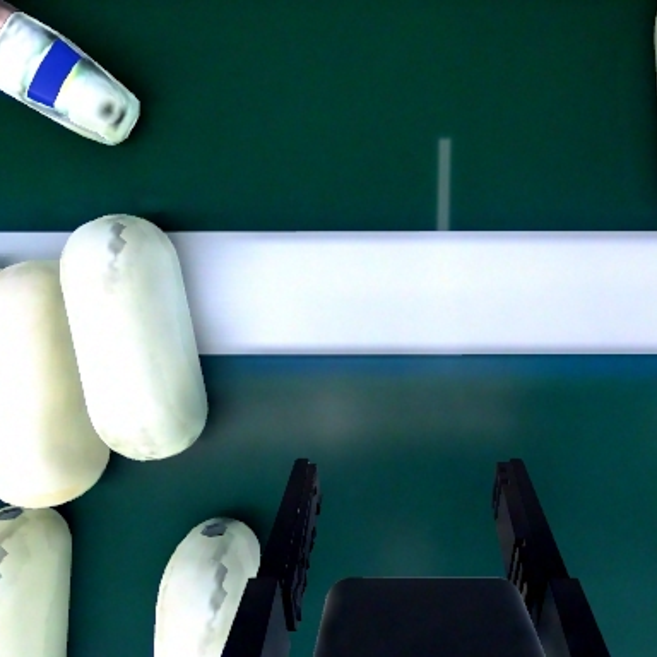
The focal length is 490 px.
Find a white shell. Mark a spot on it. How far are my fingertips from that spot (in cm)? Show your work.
Where the fingertips would meet: at (408, 481), depth ~ 13.7 cm
White shell: at (101, 257), depth ~ 16.5 cm
Ahead = object depth - fingertip depth = 16.5 - 13.7 = 2.8 cm
Right of the fingertips ~ -10.3 cm
Down from the fingertips ~ -6.7 cm
Distance = sqrt(ahead**2 + right**2 + down**2) = sqrt(2.8**2 + (-10.3)**2 + (-6.7)**2) = 12.6 cm
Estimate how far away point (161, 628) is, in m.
0.169
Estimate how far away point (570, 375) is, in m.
0.208
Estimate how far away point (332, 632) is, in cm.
5.1
